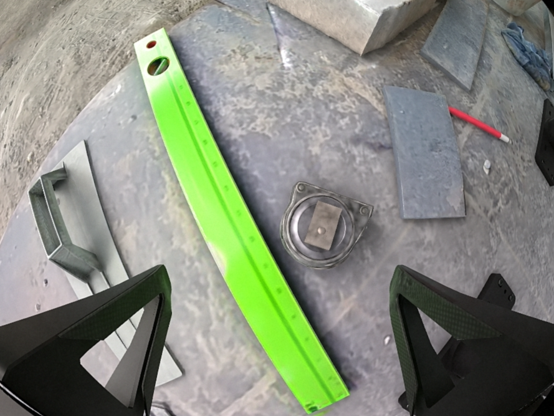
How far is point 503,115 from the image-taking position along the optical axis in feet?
0.85

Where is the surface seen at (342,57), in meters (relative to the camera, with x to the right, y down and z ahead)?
(0.081, -0.184, 0.265)

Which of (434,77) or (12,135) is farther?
(12,135)

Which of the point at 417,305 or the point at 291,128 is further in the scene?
the point at 291,128

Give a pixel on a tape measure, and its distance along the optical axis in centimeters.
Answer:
(314, 229), 19.6 centimeters

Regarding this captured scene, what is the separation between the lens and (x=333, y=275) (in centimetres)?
23.3

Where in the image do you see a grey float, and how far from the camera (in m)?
(82, 244), 0.230 m

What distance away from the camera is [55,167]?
9.51 inches

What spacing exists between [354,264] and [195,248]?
0.506 feet

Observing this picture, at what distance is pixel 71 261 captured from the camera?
0.658 ft

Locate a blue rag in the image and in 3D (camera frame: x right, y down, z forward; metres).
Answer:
[518,44], at (0.502, -0.327, 0.264)

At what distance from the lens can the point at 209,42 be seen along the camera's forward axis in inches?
10.53

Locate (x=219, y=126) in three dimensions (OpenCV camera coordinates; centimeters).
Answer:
(-6.1, -8.5, 25.1)

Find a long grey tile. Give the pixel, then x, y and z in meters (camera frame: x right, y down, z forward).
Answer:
(460, 44), at (0.292, -0.254, 0.265)

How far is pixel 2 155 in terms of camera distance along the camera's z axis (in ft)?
0.99

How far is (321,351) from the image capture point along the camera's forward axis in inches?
8.09

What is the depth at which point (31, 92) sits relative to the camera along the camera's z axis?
30.2cm

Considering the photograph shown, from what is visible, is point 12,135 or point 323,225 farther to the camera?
point 12,135

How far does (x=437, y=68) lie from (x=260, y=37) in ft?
0.82

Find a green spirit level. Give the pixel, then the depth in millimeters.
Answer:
(179,113), 234 millimeters

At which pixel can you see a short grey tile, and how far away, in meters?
(435, 191), 0.233 meters

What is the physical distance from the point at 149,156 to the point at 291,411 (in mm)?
318

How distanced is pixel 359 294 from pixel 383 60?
11.07 inches
